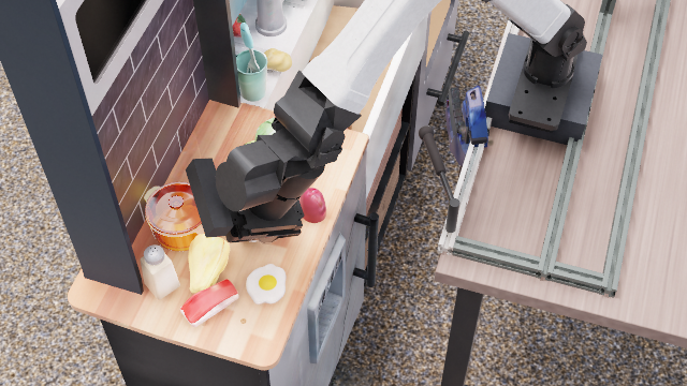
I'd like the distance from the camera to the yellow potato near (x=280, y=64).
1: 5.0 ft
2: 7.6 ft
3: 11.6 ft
1: 5.0 ft
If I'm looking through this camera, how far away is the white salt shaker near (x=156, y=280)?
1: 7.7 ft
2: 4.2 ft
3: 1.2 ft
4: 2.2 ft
2: 4.2 ft
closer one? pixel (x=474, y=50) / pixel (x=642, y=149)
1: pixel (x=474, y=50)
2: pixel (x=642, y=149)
2: pixel (x=642, y=149)
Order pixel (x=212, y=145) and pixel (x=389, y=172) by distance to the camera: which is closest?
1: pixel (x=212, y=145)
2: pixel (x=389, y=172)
1: pixel (x=212, y=145)
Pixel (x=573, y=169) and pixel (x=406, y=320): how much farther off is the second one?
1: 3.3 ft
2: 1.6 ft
2: 1.6 ft
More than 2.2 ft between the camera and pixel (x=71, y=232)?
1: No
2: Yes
2: Yes
